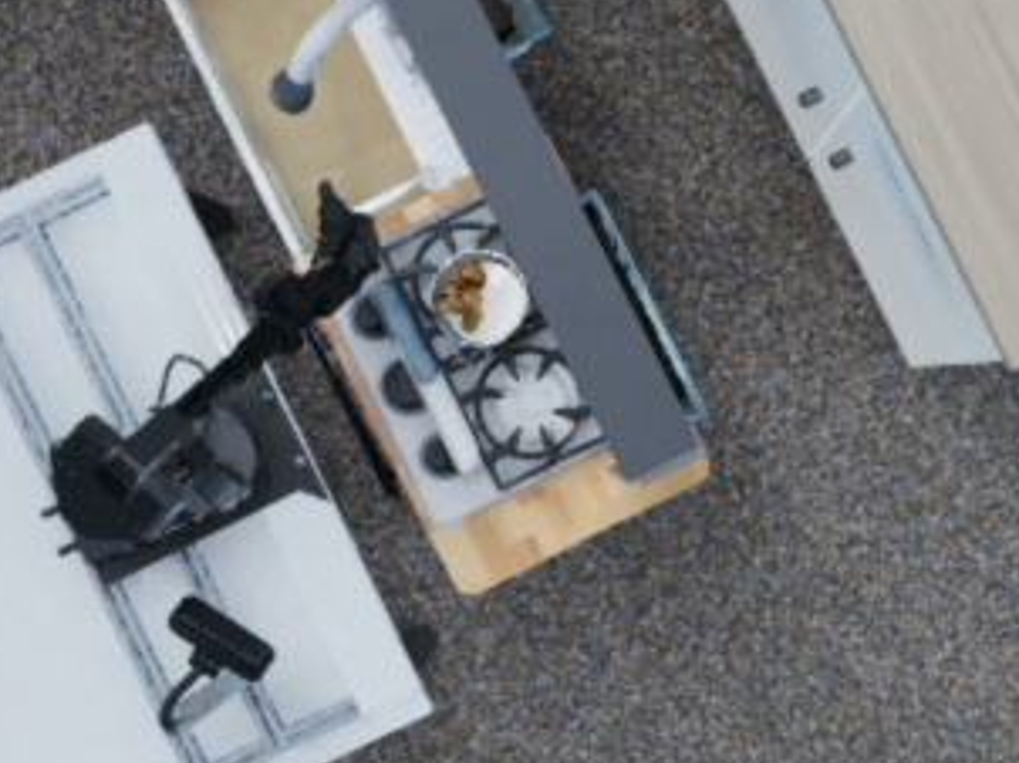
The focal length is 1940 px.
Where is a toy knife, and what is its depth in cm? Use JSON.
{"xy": [447, 427], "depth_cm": 192.8}
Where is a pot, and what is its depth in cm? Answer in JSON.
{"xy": [504, 288], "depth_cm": 192.9}
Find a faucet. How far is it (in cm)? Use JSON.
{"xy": [291, 99], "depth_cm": 179.0}
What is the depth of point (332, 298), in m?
1.662
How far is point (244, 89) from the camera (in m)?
2.064
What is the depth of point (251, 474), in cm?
183.6
